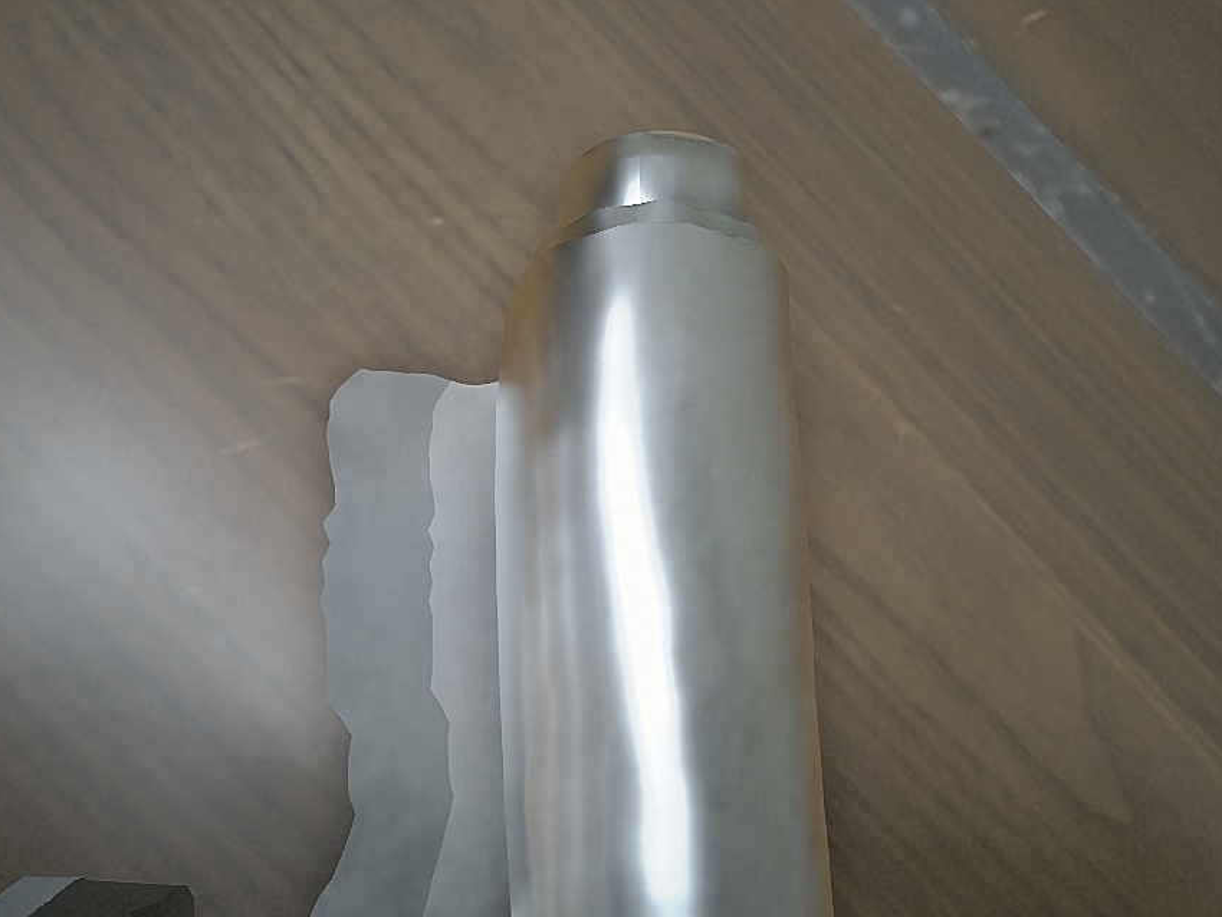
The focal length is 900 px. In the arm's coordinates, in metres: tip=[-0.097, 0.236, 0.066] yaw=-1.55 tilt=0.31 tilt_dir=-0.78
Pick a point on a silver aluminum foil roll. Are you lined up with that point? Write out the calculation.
Silver aluminum foil roll: at (666, 683)
Going straight down, the gripper lands at: (535, 853)
Gap right in the image ≈ 0.016 m
Gap up in the image ≈ 0.025 m
Image right, in the arm's axes = (cos(yaw), sin(yaw)) = (cos(-1.55), sin(-1.55)) = (0.021, -1.000)
Image up, in the arm's axes = (-sin(yaw), cos(yaw)) = (1.000, 0.021)
Move = gap right × image right + gap up × image up = 0.016 × (0.021, -1.000) + 0.025 × (1.000, 0.021) = (0.025, -0.015) m
Target = tip + move = (-0.097, 0.236) + (0.025, -0.015) = (-0.072, 0.221) m
Length of the move = √(0.025² + (-0.015)²) = 0.029 m
Lined up (within 0.02 m)? 0.029 ≥ 0.02, so no
